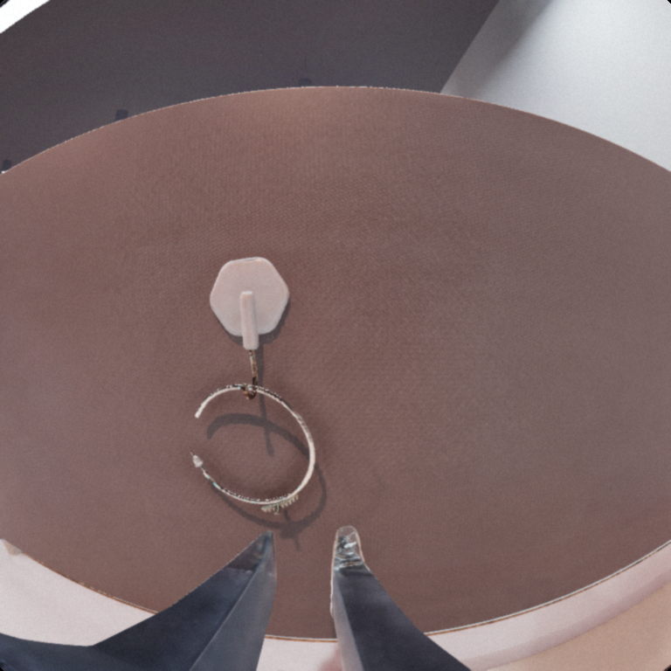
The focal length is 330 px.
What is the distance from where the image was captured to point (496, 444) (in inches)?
5.17

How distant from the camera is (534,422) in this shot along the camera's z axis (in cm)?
13.0

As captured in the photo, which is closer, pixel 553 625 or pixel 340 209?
pixel 340 209

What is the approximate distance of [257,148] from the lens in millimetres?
113

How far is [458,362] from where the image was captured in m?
0.13

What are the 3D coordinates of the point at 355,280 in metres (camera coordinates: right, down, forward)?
(0.007, -0.021, 0.121)

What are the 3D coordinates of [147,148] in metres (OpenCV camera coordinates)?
(-0.085, -0.084, 0.112)

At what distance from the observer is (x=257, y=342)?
0.394 feet

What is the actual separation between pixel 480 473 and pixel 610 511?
130mm

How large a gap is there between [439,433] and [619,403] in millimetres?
113

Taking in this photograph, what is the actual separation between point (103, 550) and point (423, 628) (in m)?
0.23

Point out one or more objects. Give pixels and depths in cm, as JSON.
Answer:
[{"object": "thin metallic hoop", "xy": [278, 501], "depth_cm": 12.2}, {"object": "white hook", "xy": [245, 281], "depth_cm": 11.8}]

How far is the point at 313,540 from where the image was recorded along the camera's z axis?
0.458ft

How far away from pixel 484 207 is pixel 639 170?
0.12 m

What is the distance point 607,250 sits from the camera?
117mm

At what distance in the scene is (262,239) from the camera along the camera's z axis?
11.9 centimetres

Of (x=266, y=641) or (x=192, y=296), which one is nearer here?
(x=192, y=296)
